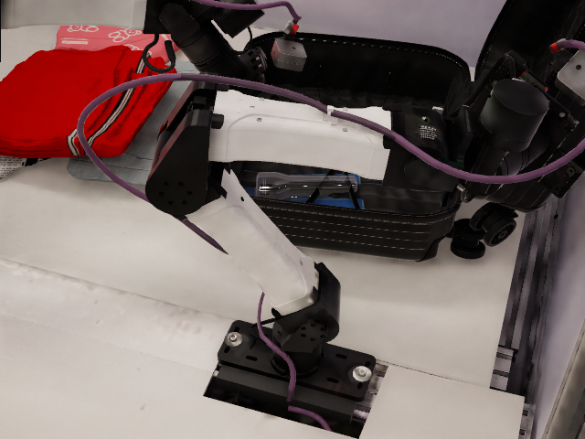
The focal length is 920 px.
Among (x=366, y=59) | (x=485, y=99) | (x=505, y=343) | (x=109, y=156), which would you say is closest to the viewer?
(x=485, y=99)

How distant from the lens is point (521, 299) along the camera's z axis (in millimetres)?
1336

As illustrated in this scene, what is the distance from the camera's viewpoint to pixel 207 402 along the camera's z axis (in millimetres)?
1177

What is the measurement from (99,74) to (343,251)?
54.0 centimetres

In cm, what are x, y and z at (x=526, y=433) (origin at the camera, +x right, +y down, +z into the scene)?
(29.3, 26.7, 115.7)

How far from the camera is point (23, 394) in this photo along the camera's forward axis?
3.878ft

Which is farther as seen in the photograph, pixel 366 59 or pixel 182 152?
pixel 366 59

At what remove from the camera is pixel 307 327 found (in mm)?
1099

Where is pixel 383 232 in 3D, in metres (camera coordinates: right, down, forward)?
(0.129, 0.019, 1.310)

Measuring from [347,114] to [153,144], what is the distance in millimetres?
662

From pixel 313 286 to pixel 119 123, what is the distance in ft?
1.755

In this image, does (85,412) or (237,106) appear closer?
(237,106)

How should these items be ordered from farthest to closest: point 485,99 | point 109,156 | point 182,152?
point 109,156 → point 485,99 → point 182,152

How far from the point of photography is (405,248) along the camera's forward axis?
1.325 meters

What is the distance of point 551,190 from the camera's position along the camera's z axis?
104.4cm

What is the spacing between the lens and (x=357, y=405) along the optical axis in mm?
1191

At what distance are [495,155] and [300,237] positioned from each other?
1.557ft

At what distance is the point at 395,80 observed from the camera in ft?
5.255

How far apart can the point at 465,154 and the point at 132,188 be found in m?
0.379

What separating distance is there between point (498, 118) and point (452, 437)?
0.445 meters

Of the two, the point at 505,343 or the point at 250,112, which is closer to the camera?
the point at 250,112

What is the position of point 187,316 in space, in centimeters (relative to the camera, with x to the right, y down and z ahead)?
(-14.5, 13.5, 127.8)

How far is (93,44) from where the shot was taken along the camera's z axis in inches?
66.59
